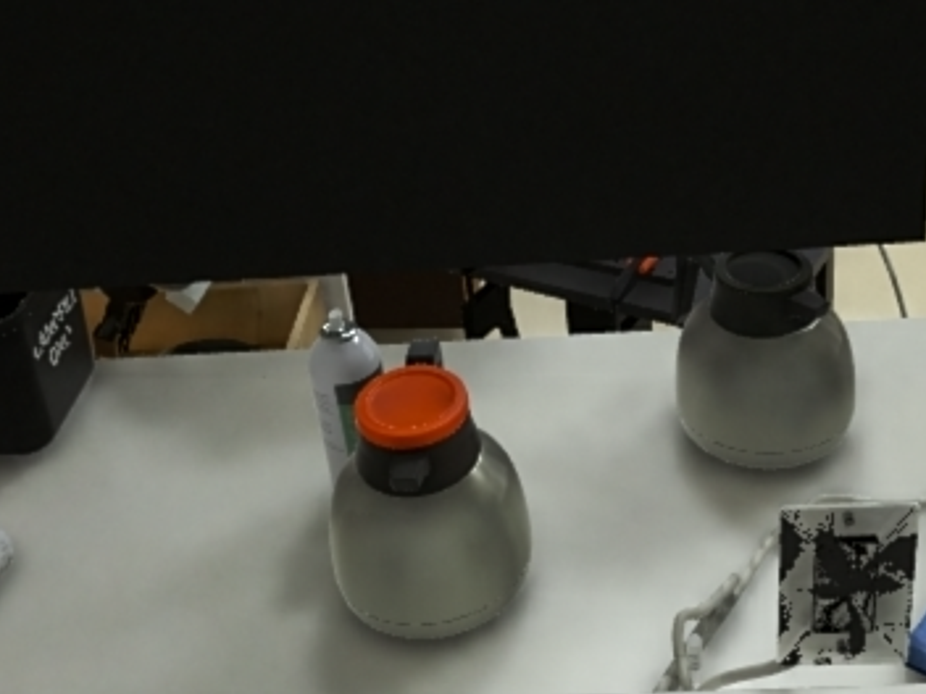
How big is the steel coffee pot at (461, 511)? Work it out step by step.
Actual span ~ 16.1 cm
Edges: (332, 549), (528, 507)
Span in the image = sqrt((528 - 332)**2 + (549 - 507)**2) = 200 px
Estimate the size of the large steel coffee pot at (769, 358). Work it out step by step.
Actual span ~ 16.2 cm
Edges: (676, 361), (854, 361)
Span in the image = 854 - 676 = 178 px
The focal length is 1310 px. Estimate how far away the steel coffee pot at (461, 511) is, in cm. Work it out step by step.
Distance from the camera = focal length * actual span / span in the image = 1310 * 16.1 / 200 = 105.5 cm
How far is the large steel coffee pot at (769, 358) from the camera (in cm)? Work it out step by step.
Distance from the camera = focal length * actual span / span in the image = 1310 * 16.2 / 178 = 119.2 cm
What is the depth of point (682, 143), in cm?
60.5
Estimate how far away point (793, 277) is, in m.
1.176
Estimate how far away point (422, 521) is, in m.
1.012
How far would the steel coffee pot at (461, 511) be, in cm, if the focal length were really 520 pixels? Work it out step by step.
Distance from the camera = focal length * actual span / span in the image = 520 * 16.1 / 200 = 41.9 cm
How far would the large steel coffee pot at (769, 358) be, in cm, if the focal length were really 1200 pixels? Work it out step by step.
Distance from the camera = focal length * actual span / span in the image = 1200 * 16.2 / 178 = 109.2 cm
